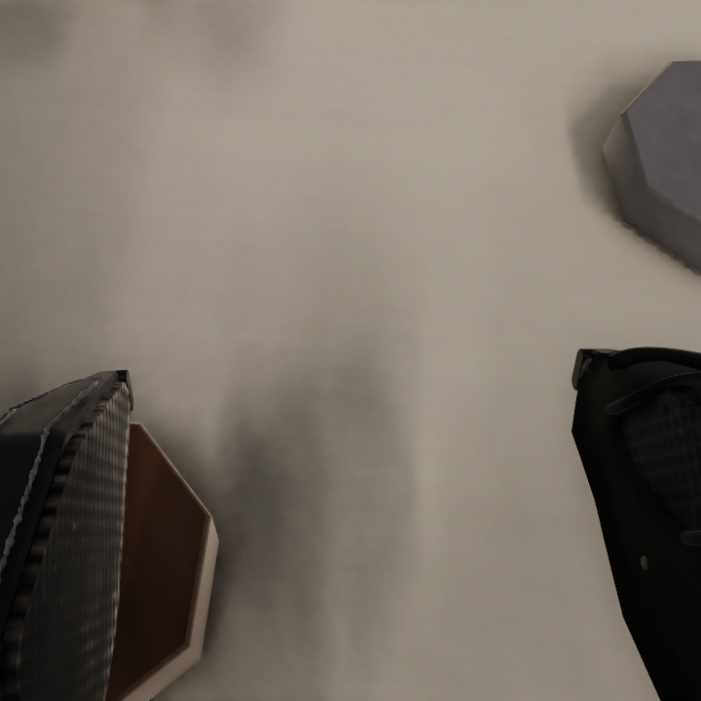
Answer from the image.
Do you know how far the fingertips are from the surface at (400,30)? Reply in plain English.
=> The Euclidean distance from the gripper fingertips to the surface at (400,30) is 4.3 in.
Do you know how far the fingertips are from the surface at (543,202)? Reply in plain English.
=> The Euclidean distance from the gripper fingertips to the surface at (543,202) is 3.2 in.
